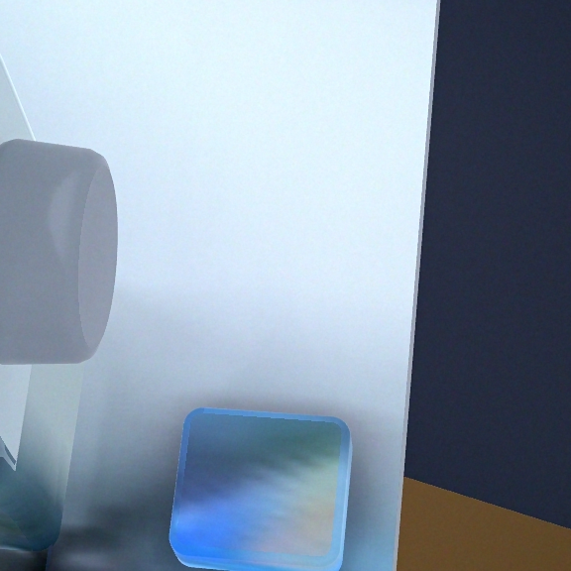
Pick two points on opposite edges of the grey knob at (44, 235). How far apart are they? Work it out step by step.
Actual span ≈ 7.4 cm
Opposite edges: (44, 142), (44, 363)
Apparent span = 363 − 142 = 221 px
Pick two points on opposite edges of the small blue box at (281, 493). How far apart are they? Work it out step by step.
Actual span ≈ 6.9 cm
Opposite edges: (175, 484), (347, 499)
Apparent span = √((347 − 175)² + (499 − 484)²) = 173 px
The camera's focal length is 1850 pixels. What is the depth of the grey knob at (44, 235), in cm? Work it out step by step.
Distance = focal length × actual span / apparent span = 1850 × 7.4 / 221 = 61.9 cm
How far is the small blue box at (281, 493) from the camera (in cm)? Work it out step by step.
Distance = focal length × actual span / apparent span = 1850 × 6.9 / 173 = 73.8 cm
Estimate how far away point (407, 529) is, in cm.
115.8
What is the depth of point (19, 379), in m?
0.677
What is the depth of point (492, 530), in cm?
115.2
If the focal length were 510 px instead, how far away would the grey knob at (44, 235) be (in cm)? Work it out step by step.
Distance = focal length × actual span / apparent span = 510 × 7.4 / 221 = 17.1 cm
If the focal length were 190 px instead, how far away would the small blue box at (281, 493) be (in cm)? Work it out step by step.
Distance = focal length × actual span / apparent span = 190 × 6.9 / 173 = 7.6 cm
